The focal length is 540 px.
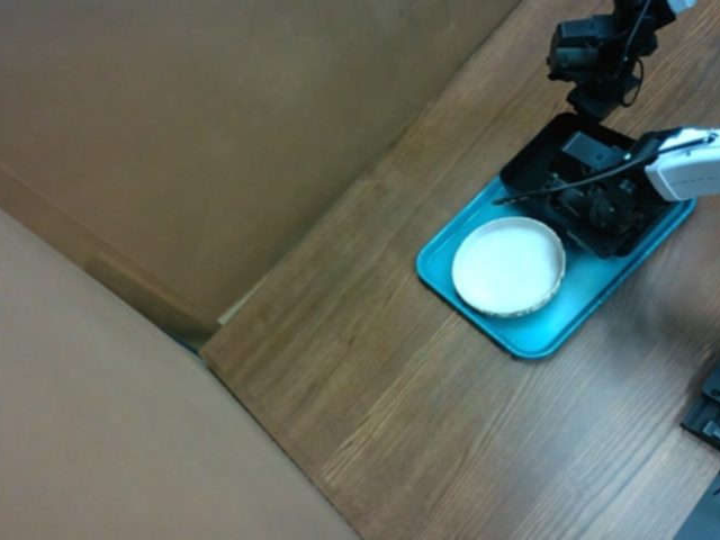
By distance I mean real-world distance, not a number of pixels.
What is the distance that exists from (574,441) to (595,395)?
76mm

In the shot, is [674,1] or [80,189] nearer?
[674,1]

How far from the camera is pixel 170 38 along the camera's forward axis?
2.615 feet

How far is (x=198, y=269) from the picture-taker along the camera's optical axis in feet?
3.536

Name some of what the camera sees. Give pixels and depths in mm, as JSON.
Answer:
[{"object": "white plate", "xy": [492, 261], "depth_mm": 943}]

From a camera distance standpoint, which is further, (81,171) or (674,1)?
(81,171)

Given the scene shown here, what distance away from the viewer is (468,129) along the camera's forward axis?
1.138 m

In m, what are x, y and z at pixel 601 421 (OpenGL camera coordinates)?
(0.345, -0.217, -0.778)

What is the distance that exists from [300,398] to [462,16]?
86.2 cm

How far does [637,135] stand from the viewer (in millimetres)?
988

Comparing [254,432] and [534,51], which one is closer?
[254,432]

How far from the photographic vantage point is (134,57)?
30.76 inches

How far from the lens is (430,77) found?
1187mm

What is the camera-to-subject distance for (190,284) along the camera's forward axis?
1089mm

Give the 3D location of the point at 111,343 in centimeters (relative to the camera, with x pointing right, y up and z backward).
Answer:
(-30.6, -9.1, -66.5)

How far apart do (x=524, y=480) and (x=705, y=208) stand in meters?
0.524

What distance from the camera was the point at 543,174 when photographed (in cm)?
98.2

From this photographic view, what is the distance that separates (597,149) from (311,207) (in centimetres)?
63.6
